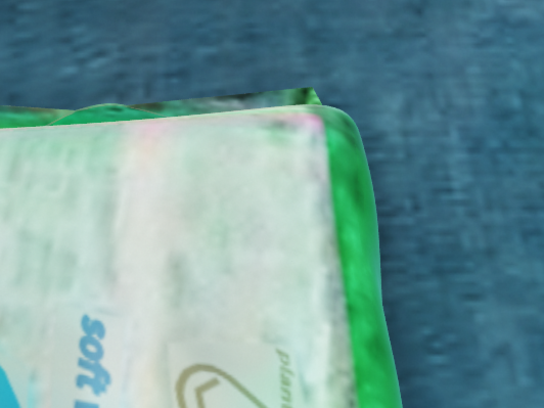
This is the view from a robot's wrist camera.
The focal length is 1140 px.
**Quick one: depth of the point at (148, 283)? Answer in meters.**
0.153 meters

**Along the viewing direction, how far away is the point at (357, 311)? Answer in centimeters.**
15.6 centimeters

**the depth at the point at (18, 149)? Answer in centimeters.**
16.6 centimeters

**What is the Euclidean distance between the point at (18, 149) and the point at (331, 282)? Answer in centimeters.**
5.0 centimeters

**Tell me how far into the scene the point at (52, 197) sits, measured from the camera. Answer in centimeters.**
16.1 centimeters

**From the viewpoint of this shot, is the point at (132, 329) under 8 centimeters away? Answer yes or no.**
No

